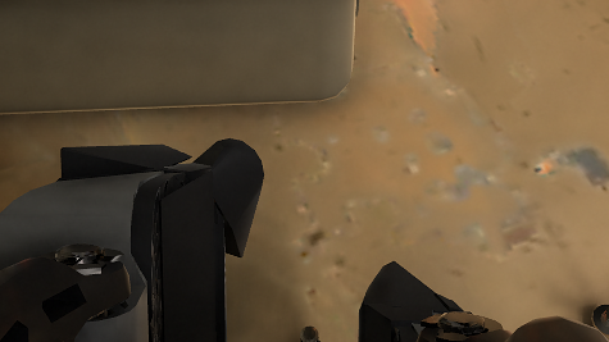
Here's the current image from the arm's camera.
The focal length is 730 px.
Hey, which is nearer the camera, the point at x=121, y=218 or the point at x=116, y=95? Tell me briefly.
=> It's the point at x=121, y=218.
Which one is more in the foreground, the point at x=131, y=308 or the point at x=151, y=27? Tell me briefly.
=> That's the point at x=131, y=308.
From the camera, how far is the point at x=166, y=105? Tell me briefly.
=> About 17.8 centimetres from the camera.
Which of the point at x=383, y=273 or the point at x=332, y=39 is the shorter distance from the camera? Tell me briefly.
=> The closer one is the point at x=383, y=273.
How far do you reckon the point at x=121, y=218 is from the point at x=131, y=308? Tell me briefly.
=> Around 1.3 centimetres, point to point.
